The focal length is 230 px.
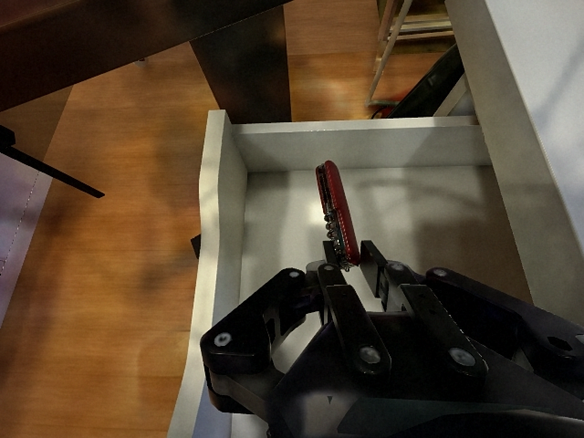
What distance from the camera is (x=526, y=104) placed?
0.130 meters

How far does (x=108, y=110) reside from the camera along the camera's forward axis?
1122mm

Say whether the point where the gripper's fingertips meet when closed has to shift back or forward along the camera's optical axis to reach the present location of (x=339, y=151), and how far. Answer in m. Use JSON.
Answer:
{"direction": "forward", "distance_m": 0.084}

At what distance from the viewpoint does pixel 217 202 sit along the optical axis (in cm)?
18.8

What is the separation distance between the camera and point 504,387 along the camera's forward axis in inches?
2.48

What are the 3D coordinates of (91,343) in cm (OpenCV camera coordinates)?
(-67.9, 42.2, 79.3)

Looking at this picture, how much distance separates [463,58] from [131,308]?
1.043 meters

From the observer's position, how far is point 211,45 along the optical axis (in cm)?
23.5

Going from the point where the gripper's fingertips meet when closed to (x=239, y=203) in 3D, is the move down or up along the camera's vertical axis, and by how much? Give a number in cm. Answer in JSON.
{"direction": "up", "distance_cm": 4.1}

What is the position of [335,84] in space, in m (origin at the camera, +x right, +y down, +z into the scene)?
(0.202, -0.627, 1.090)

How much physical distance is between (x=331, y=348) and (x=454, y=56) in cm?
91.0

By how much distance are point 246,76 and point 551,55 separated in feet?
0.865

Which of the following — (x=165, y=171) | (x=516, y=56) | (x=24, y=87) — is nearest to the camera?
(x=516, y=56)

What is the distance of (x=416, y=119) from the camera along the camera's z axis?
0.722 feet

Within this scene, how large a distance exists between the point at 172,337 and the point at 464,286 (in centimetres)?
90.8

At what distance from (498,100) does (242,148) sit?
8.17 inches

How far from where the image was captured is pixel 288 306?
118mm

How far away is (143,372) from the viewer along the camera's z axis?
756mm

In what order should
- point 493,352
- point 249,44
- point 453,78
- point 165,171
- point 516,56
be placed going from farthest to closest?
point 165,171
point 453,78
point 249,44
point 516,56
point 493,352

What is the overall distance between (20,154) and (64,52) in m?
0.238

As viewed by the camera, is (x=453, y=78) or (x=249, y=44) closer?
(x=249, y=44)

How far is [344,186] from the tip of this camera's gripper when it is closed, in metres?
0.131

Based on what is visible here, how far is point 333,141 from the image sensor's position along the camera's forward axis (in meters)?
0.236

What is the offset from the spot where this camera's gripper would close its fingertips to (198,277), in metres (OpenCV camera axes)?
(-0.111, 0.020, 0.013)

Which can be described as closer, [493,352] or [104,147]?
[493,352]

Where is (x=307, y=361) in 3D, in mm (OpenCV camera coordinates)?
(5, 44, 73)
